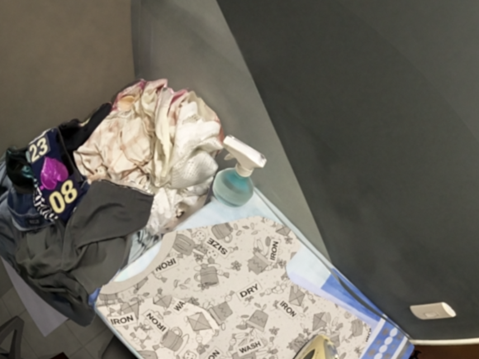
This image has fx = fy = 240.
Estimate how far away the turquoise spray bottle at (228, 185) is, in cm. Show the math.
Physical size ≈ 9.1 cm
Endpoints: (215, 177), (250, 198)
Apparent size = √((250 − 215)² + (198 − 177)²) = 41 px
Depth = focal length × physical size / apparent size = 240 × 9.1 / 41 = 53.3 cm
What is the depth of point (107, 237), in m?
0.45
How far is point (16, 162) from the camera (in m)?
0.36
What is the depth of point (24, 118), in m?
0.44
